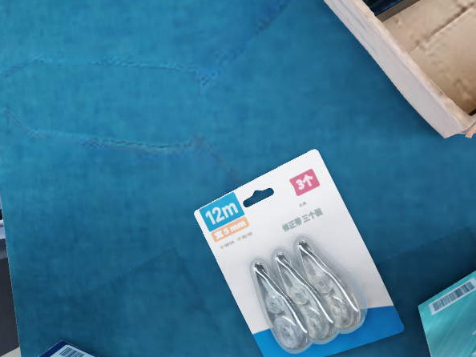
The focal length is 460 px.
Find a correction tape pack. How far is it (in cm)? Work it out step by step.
Location: (272, 272)
Endpoints: (254, 180), (340, 352)
Size in the image = √((340 - 254)² + (352 - 180)²) = 192 px
Actual size ≈ 16.2 cm
Depth = focal length · actual size / size in the image = 460 · 16.2 / 192 = 38.8 cm
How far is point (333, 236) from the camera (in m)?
0.380
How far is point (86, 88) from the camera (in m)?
0.444
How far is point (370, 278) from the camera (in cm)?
37.6
